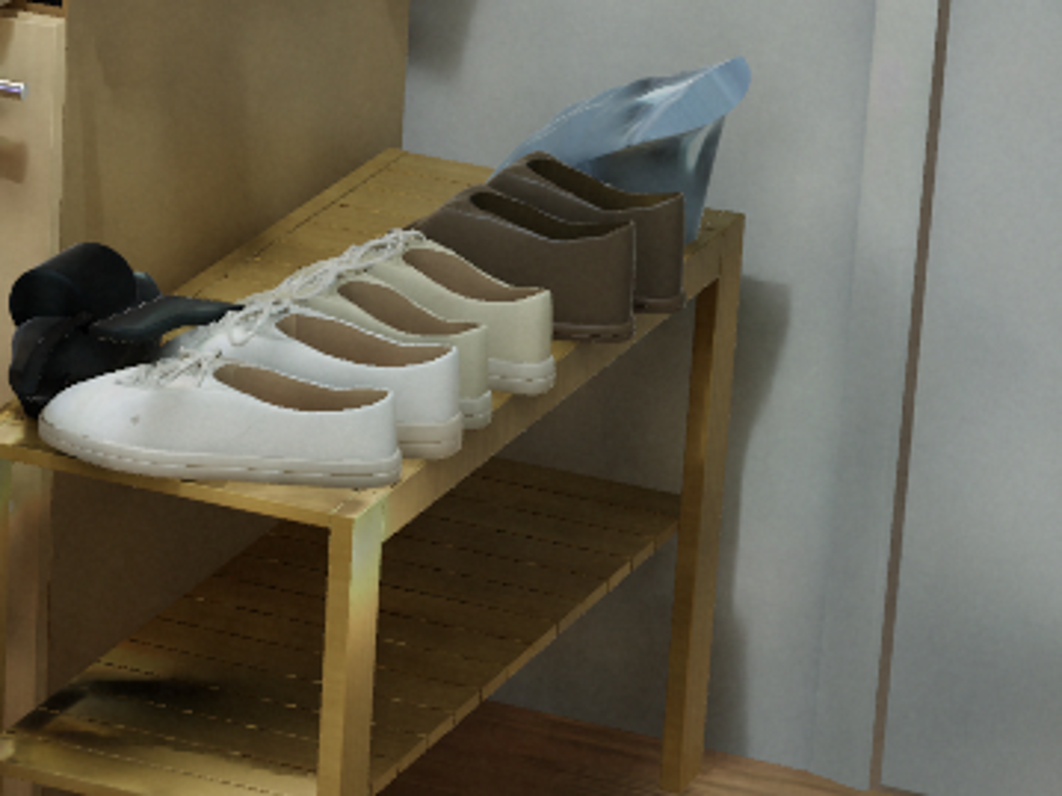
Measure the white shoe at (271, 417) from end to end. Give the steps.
Real span ≈ 22.7 cm
Opposite edges: (50, 403), (395, 425)
Span in the image = √((395 - 50)² + (425 - 403)²) = 346 px
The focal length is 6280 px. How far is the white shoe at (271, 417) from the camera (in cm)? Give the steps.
Distance = focal length · real span / span in the image = 6280 · 22.7 / 346 = 412.0 cm
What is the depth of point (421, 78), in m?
4.69
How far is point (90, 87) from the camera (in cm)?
419.1
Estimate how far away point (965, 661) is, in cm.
464.0
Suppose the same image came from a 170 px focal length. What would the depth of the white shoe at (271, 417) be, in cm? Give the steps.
Distance = focal length · real span / span in the image = 170 · 22.7 / 346 = 11.2 cm
